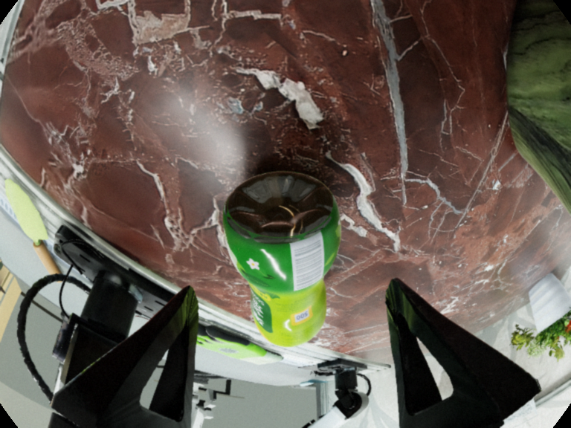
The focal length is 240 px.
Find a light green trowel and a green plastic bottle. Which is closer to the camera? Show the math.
Light green trowel: pixel (25, 205), depth ≈ 15.0 cm
Green plastic bottle: pixel (285, 258), depth ≈ 10.3 cm
Comparison: 10.3 < 15.0
Answer: green plastic bottle
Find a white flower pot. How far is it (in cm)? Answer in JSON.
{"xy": [539, 297], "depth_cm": 30.2}
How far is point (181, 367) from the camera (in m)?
0.080
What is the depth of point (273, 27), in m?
0.090
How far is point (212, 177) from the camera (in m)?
0.152
